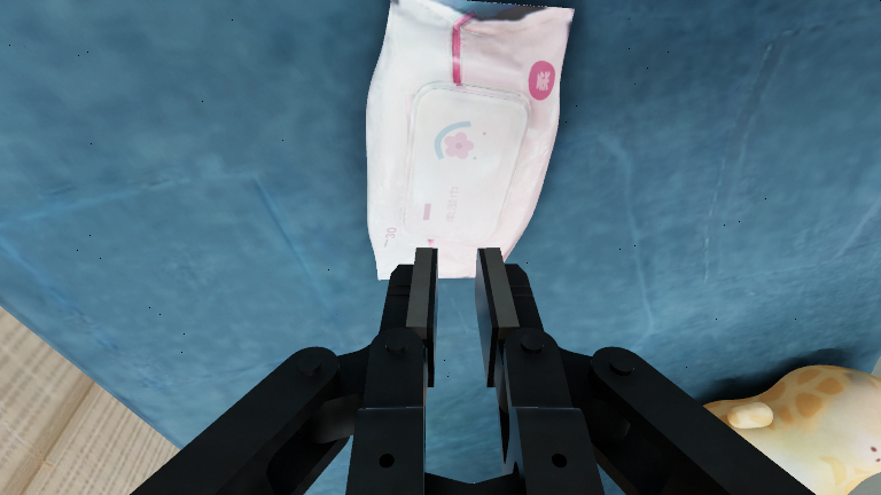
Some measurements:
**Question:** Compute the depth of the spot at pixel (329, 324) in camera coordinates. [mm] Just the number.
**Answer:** 366

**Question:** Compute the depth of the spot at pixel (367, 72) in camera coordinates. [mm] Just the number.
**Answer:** 247

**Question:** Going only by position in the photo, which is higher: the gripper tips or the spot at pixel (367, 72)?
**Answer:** the spot at pixel (367, 72)

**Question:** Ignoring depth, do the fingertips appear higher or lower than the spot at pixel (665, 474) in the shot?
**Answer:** higher

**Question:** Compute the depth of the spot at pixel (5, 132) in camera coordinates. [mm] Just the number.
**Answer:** 256

